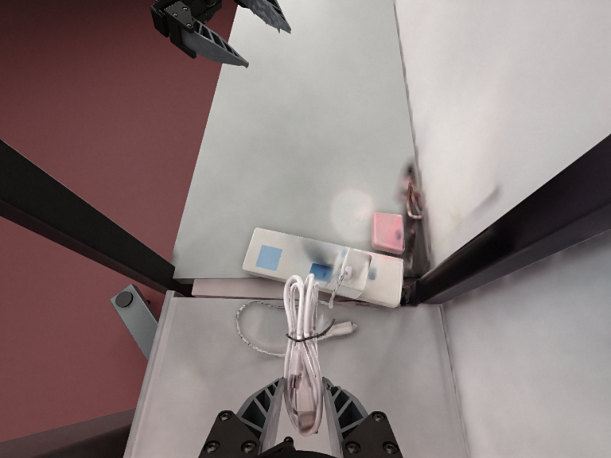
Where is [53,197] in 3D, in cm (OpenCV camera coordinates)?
(-19.2, -2.4, 21.5)

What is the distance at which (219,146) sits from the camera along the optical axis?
51.0 centimetres

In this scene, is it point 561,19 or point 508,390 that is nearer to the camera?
point 561,19

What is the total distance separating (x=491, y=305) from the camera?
285mm

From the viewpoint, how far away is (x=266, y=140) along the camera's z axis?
0.52m

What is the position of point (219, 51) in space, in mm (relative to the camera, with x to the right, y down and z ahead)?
(-93, -193, 306)

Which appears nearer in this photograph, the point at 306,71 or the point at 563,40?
the point at 563,40

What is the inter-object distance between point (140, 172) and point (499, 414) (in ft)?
5.20

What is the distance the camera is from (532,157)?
0.782 ft

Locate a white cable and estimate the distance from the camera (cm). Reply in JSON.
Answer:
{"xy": [348, 326], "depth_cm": 36.9}

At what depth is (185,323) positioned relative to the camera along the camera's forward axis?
380mm

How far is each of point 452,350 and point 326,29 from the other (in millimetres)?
704

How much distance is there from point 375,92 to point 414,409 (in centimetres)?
54.1

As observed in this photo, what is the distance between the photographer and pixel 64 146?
1477 millimetres

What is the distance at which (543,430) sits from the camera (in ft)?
0.72

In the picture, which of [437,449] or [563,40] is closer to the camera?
[563,40]

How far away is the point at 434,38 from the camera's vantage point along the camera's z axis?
45.6 cm

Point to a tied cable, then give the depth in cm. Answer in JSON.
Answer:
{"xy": [309, 402], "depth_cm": 17.6}

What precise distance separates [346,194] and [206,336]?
11.64 inches
